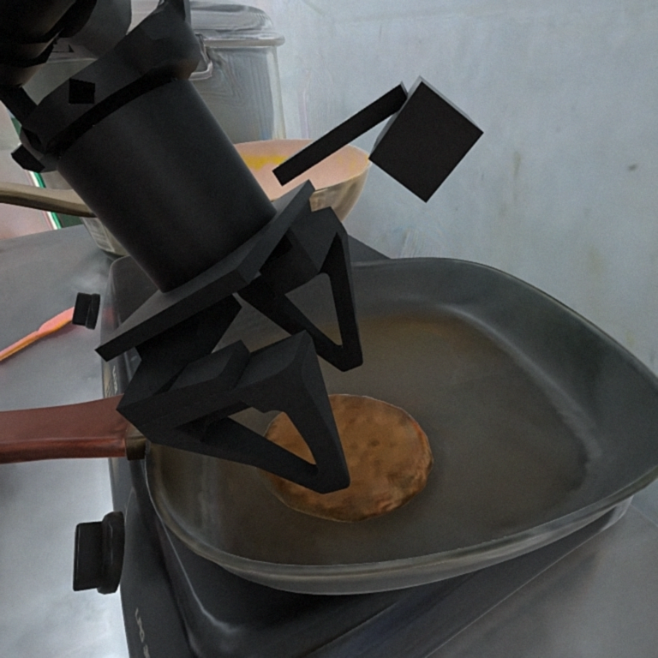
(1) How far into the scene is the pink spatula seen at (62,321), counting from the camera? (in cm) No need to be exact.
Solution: 65 cm.
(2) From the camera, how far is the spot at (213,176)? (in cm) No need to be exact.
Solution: 14 cm.
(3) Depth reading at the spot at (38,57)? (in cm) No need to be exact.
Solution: 15 cm.
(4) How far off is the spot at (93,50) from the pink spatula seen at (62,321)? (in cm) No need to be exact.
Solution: 59 cm.
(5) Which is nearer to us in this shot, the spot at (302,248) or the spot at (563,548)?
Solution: The spot at (302,248).
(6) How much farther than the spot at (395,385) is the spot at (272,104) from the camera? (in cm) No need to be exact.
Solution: 50 cm.
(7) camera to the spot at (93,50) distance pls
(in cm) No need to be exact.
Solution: 16 cm.
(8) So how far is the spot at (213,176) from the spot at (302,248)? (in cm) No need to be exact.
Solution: 4 cm.
